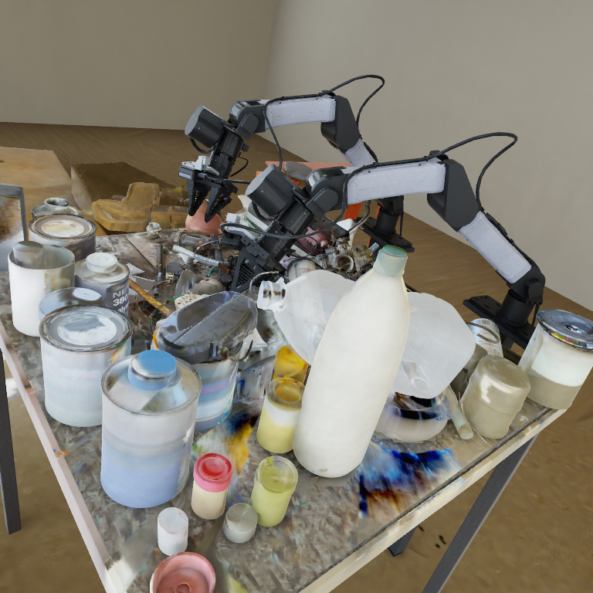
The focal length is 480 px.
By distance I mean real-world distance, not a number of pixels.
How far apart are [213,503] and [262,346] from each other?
0.260m

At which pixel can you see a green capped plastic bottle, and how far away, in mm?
(357, 399), 543 mm

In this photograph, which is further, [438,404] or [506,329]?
[506,329]

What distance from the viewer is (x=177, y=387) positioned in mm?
496

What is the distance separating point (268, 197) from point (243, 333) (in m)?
0.298

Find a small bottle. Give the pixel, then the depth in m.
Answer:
[172, 519], 0.480 m

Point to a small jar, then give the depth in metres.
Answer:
[275, 492], 0.513 metres

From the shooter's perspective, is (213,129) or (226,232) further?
(213,129)

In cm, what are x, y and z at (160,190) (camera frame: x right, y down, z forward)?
(-67.6, -52.7, 238.2)

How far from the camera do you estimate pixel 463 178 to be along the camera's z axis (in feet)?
2.775

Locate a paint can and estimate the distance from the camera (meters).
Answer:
(557, 391), 0.841 meters

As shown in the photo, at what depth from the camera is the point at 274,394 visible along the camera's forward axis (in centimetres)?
61.0

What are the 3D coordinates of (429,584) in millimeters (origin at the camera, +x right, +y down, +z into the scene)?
(341, 737, 1231)

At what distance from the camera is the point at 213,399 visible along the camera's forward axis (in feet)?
2.040

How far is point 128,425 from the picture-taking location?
473 mm

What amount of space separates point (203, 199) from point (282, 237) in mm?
420

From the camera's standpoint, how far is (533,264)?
1.013 metres

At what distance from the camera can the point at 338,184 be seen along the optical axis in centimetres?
82.9

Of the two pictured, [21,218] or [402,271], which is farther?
[21,218]

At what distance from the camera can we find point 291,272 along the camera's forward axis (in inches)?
34.84

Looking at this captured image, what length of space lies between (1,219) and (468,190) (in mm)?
817

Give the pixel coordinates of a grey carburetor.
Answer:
(338, 263)
